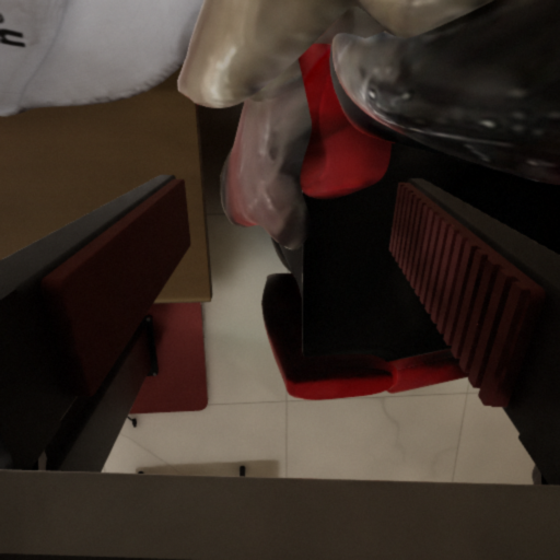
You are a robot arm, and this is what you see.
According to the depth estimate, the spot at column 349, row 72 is 16 cm from the camera.
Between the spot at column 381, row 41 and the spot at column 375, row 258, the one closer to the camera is the spot at column 381, row 41.
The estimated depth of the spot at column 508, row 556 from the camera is 2 cm.
